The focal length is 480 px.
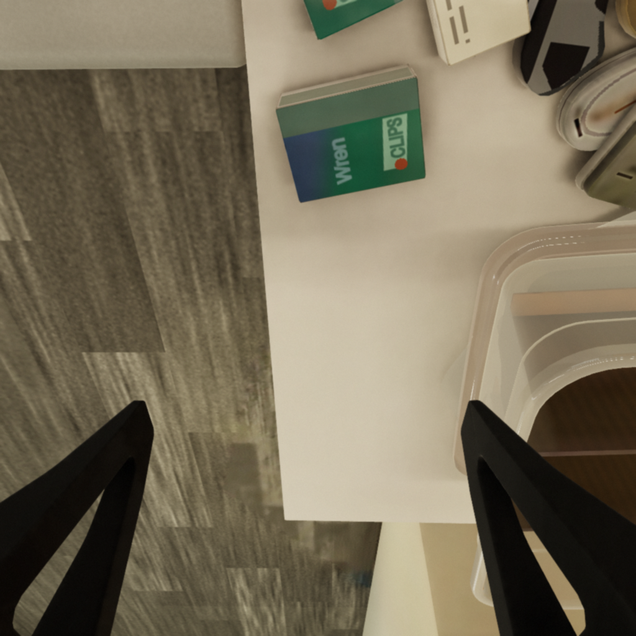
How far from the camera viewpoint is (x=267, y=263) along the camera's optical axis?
342 millimetres

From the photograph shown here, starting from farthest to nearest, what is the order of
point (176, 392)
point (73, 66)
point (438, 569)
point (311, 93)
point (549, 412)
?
1. point (176, 392)
2. point (438, 569)
3. point (73, 66)
4. point (549, 412)
5. point (311, 93)

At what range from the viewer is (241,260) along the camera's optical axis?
47.50 inches

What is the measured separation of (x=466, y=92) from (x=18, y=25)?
0.76 meters

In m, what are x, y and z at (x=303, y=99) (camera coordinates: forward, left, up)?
(0.250, 0.008, 0.114)

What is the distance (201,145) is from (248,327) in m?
0.51

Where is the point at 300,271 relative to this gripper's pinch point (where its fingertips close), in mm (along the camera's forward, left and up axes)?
(209, 10, 61)

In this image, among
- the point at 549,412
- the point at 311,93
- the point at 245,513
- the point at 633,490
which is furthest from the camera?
the point at 245,513

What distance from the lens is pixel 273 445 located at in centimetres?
167.2

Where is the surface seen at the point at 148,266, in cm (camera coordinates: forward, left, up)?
(122.0, 43.2, 13.2)

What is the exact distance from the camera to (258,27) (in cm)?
25.2

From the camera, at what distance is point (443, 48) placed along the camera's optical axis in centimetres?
23.4

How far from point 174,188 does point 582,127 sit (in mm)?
970

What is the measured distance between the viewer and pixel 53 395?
1.53 meters

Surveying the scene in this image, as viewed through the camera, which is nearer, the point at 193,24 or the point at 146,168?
the point at 193,24

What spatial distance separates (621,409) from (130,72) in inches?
39.78

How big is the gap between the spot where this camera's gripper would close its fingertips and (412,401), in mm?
308

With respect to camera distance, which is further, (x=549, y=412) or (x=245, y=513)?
(x=245, y=513)

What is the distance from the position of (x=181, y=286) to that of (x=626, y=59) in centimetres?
113.7

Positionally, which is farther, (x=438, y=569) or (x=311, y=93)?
(x=438, y=569)

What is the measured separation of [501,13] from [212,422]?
1522 mm

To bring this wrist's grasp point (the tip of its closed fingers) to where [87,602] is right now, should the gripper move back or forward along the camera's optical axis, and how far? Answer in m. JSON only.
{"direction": "back", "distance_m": 0.027}

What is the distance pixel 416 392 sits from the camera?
42.1cm

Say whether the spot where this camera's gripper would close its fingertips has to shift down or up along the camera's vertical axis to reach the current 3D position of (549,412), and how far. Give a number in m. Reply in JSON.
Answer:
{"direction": "down", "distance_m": 0.029}

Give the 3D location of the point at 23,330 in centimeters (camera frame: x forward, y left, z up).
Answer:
(135.8, 83.5, -3.4)

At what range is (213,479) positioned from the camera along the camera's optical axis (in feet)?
5.92

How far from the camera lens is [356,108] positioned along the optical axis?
0.810 feet
